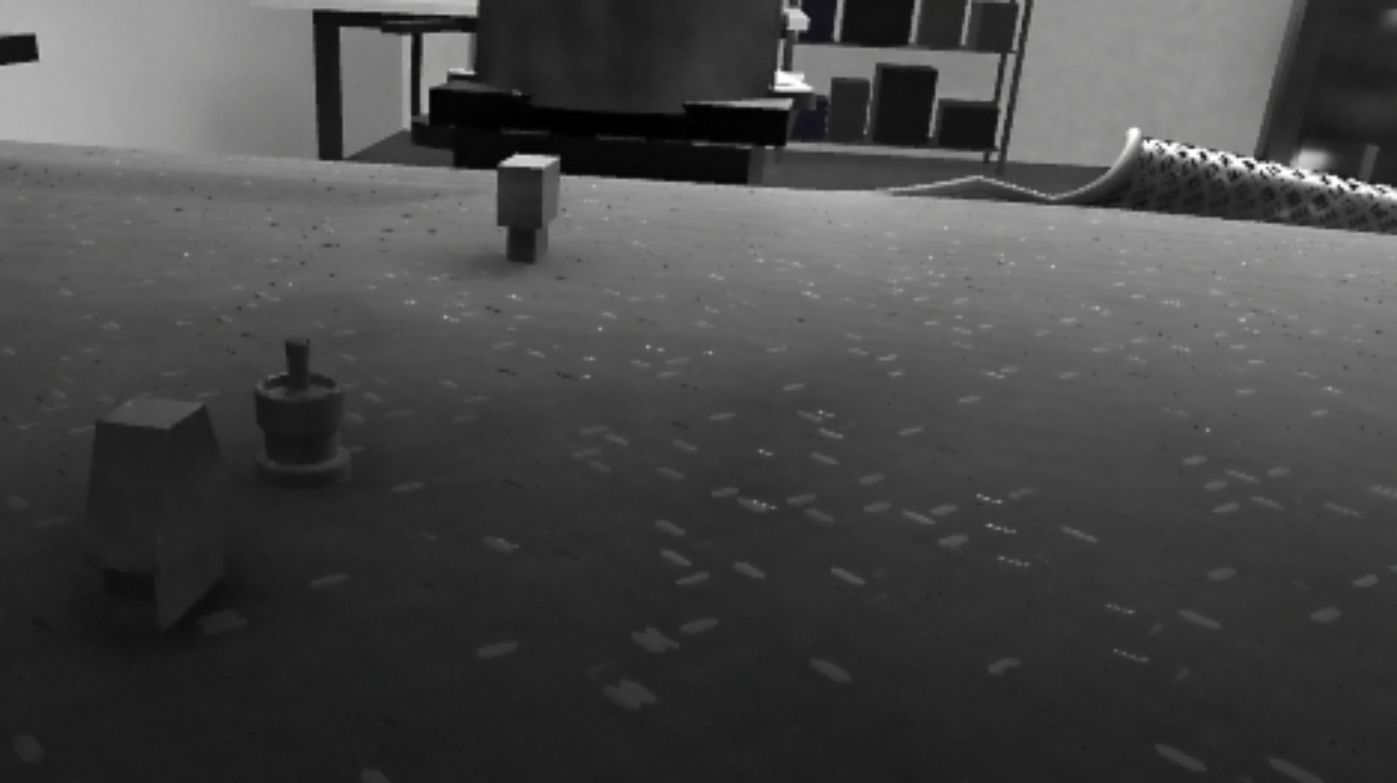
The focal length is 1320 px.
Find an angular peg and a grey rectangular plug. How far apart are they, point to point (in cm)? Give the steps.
Angular peg: pixel (150, 579), depth ~ 15.7 cm
Grey rectangular plug: pixel (528, 206), depth ~ 34.6 cm
Offset in the image plane ~ 10.4 cm
Depth offset = 34.6 - 15.7 = 18.9 cm
Distance = sqrt(offset in the image plane**2 + depth offset**2) = sqrt(10.4**2 + 18.9**2) = 21.6 cm
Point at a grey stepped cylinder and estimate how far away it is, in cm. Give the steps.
Pixel: (287, 418)
Edges: (299, 336), (304, 487)
Size in the image = sqrt((304 - 299)**2 + (487 - 336)**2) = 151 px
Actual size ~ 2.3 cm
Depth = focal length * actual size / size in the image = 1320 * 2.3 / 151 = 20.1 cm
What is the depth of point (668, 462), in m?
0.219
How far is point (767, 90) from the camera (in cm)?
63.3
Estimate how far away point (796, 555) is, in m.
0.187
